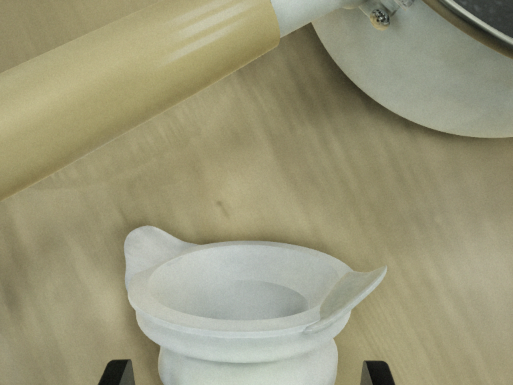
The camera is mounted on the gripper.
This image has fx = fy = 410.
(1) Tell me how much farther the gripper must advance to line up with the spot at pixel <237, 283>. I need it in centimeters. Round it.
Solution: 3 cm.
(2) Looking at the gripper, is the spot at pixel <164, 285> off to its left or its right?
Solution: Left.
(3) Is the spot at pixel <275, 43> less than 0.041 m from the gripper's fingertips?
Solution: No.
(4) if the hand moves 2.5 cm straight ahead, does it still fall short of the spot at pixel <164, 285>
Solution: No.
